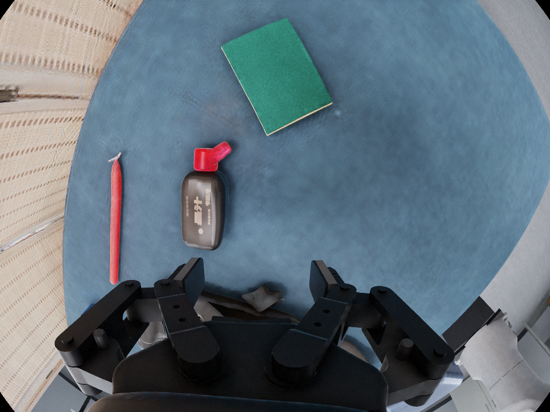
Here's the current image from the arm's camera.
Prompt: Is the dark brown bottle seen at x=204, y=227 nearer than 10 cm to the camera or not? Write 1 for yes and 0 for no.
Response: 0

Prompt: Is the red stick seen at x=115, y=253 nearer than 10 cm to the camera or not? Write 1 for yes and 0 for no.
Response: 0

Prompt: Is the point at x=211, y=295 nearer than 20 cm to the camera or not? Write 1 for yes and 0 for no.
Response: 0

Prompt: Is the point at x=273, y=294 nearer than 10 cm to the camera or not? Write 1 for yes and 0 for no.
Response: 0

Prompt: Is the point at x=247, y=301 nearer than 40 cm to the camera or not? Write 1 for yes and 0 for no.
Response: 1

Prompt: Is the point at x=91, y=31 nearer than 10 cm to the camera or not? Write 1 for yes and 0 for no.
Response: 0

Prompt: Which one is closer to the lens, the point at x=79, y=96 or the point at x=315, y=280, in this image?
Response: the point at x=315, y=280

